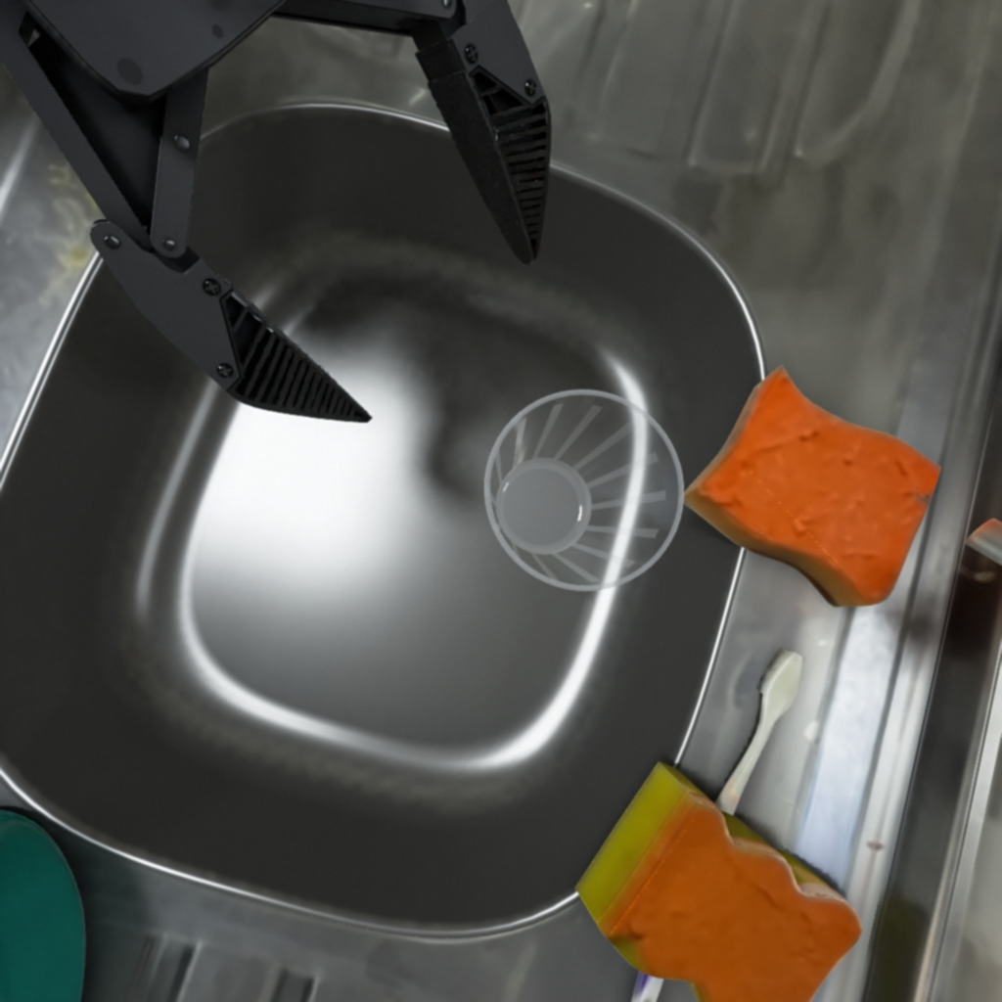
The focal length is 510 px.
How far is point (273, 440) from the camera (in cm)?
34.2
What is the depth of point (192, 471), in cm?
33.3
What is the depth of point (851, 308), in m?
0.267
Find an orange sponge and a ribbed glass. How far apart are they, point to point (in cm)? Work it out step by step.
Orange sponge: pixel (853, 494), depth ≈ 23.2 cm
Ribbed glass: pixel (548, 523), depth ≈ 35.2 cm
Difference in the image plane ≈ 12.9 cm
Depth difference = 35.2 - 23.2 = 12.0 cm
Straight-line distance = √(difference in the image plane² + depth difference²) = √(12.9² + 12.0²) = 17.6 cm
